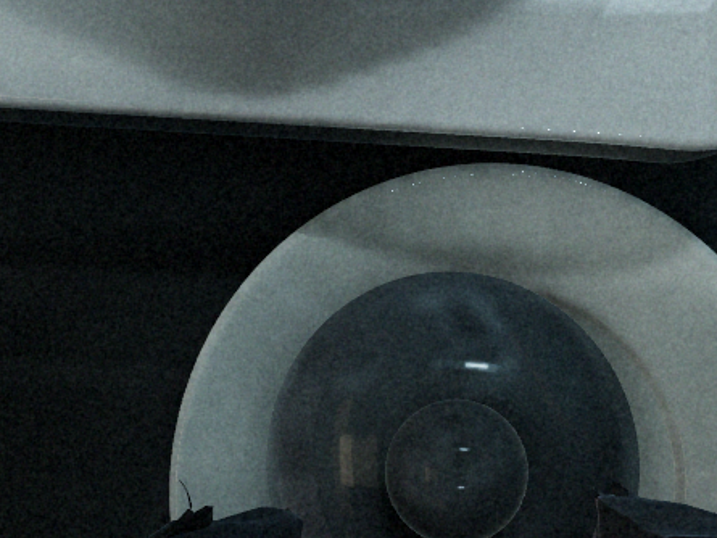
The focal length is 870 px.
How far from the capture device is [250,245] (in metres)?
0.153

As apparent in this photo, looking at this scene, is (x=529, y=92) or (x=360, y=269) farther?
(x=360, y=269)

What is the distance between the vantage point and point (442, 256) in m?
0.142

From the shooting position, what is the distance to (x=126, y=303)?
0.502ft

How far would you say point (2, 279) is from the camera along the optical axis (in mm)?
156

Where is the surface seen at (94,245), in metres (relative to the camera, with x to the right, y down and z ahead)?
(-0.045, -0.004, 0.155)

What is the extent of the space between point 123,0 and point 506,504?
0.087 metres

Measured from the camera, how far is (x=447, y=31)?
12.0 centimetres

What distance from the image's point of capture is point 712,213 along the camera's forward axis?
14.5 cm

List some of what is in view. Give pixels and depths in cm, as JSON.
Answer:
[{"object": "kettle lid", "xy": [397, 474], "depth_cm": 11.5}]

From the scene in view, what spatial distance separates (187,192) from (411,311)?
0.048 m

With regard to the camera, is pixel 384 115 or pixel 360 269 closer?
pixel 384 115

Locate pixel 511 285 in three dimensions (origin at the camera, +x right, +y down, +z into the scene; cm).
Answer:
(2.4, 0.3, 13.6)

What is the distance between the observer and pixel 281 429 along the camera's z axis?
0.443 feet

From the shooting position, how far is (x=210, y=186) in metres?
0.155

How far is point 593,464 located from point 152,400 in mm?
74
